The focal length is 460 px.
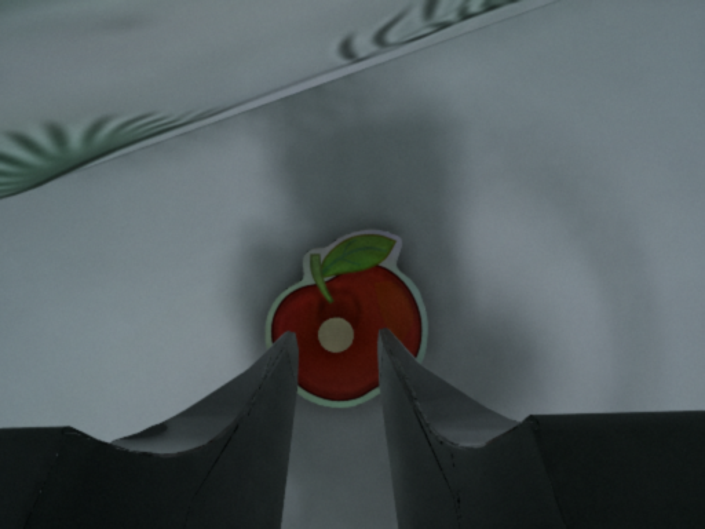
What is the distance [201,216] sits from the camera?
172mm

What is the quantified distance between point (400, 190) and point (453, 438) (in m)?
0.12

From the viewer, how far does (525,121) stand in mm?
170

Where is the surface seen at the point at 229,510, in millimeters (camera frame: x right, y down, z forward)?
(-20, 40, 74)

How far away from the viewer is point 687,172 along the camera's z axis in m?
0.17

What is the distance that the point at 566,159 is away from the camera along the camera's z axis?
17.2 centimetres

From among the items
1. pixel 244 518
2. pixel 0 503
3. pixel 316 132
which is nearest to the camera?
pixel 0 503

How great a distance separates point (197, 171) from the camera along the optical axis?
0.17 metres

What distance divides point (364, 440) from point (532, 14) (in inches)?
6.87

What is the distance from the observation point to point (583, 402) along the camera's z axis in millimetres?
188

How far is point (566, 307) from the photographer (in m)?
0.18

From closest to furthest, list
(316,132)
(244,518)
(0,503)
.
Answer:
(0,503), (244,518), (316,132)

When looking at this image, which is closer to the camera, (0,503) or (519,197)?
(0,503)

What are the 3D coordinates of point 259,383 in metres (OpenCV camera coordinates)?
(-0.020, 0.026, 0.098)

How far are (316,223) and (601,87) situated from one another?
4.60 inches

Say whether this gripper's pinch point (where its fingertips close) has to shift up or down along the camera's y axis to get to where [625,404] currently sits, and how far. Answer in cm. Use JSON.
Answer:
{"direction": "down", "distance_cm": 3.9}

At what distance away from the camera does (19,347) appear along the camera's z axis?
178 mm

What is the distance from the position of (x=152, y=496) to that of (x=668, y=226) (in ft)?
0.65

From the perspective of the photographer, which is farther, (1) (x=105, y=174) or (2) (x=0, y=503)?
(1) (x=105, y=174)

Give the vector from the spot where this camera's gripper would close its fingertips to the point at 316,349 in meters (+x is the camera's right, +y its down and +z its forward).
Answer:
(-0.009, 0.014, 0.034)

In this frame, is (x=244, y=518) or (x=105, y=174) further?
(x=105, y=174)

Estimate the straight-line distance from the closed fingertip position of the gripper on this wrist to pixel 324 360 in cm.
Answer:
4.0

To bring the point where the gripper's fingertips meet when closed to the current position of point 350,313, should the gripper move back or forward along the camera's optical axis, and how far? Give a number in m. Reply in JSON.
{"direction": "forward", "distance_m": 0.033}

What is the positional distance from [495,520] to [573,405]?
0.17 meters

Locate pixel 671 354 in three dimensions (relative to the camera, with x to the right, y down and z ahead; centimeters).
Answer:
(13.0, 3.7, 18.6)

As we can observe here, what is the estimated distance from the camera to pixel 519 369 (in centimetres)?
18.5

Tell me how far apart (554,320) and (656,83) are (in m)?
0.10
